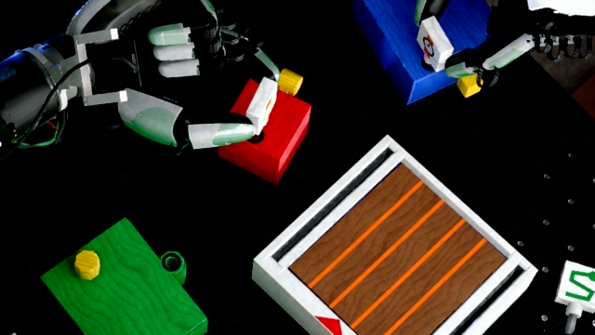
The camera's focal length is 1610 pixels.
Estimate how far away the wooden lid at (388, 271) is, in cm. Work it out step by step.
Physical size ~ 13.2 cm
Edge pixels: (341, 319), (452, 208)
Apparent size = sqrt((452 - 341)**2 + (319 - 208)**2) = 157 px
Depth = focal length * physical size / apparent size = 1610 * 13.2 / 157 = 135.4 cm
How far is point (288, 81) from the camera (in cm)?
133.7
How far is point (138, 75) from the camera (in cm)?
114.4
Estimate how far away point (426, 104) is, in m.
1.397
